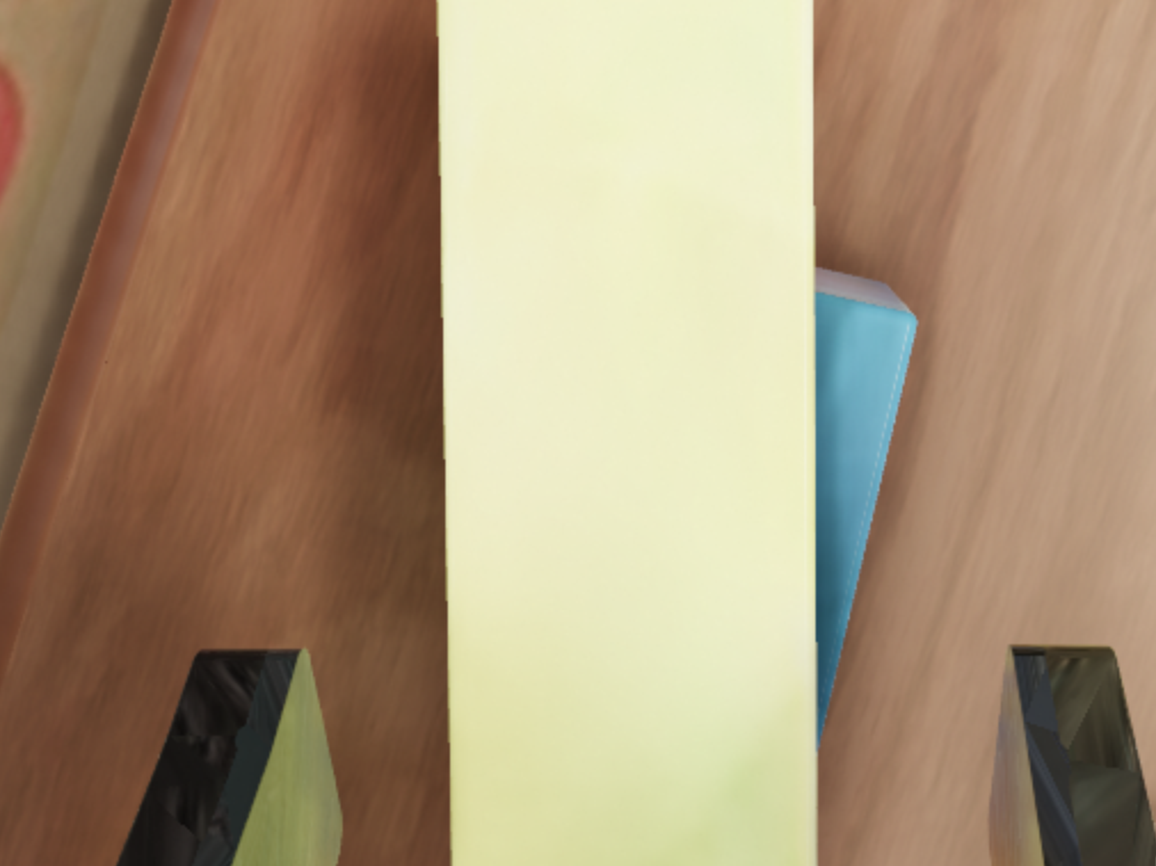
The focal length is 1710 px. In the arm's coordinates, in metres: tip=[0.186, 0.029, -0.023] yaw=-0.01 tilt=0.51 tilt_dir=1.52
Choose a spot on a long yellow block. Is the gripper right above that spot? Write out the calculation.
Long yellow block: pixel (647, 533)
Spot straight below the gripper: (668, 660)
Gap right in the image ≈ -0.002 m
Gap up in the image ≈ 0.010 m
Image right, in the arm's axes = (cos(yaw), sin(yaw)) = (cos(-0.01), sin(-0.01)) = (1.000, -0.010)
Image up, in the arm's axes = (-sin(yaw), cos(yaw)) = (0.010, 1.000)
Move = gap right · image right + gap up · image up = -0.002 · (1.000, -0.010) + 0.010 · (0.010, 1.000) = (-0.002, 0.010) m
Target = tip + move = (0.186, 0.029) + (-0.002, 0.010) = (0.184, 0.039) m
Length of the move = √((-0.002)² + 0.010²) = 0.010 m
Lined up (within 0.02 m)? 0.010 < 0.02, so yes
